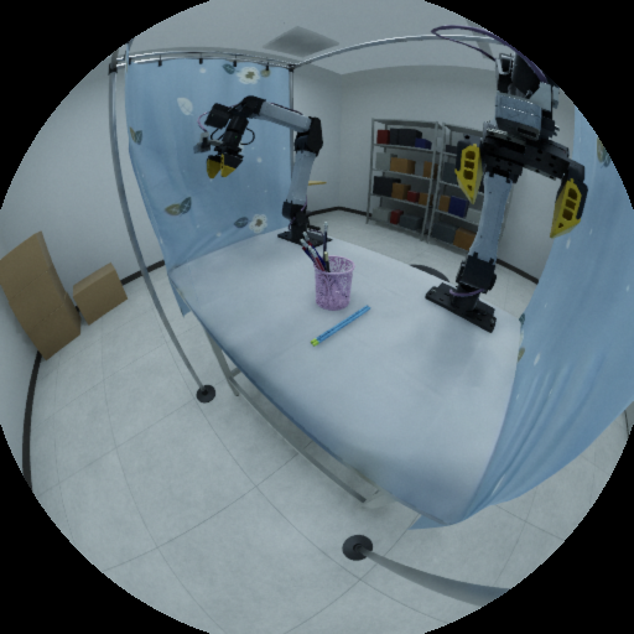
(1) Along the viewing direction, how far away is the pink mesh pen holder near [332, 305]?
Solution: 49.5 centimetres
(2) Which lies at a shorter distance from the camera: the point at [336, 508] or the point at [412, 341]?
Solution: the point at [412, 341]
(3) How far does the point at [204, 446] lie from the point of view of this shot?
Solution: 89.7 centimetres
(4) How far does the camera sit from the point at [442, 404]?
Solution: 31.6 centimetres
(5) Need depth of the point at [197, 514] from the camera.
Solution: 62.8 centimetres
